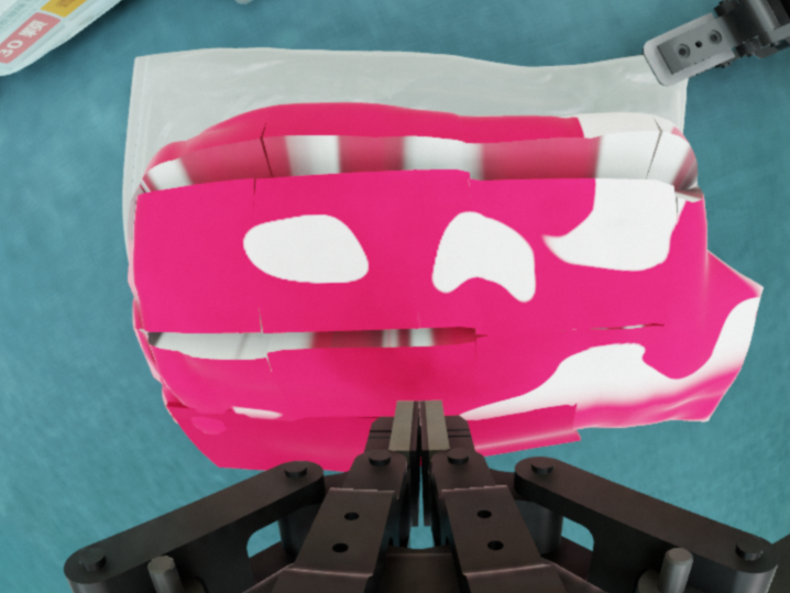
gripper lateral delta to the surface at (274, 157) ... 4.7 cm to the left
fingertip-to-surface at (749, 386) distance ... 24.4 cm
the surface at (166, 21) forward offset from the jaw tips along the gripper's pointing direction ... 12.7 cm
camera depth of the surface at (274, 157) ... 15.5 cm
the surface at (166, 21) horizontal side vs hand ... left
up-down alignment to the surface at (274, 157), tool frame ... 8.5 cm up
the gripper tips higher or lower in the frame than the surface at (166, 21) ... lower
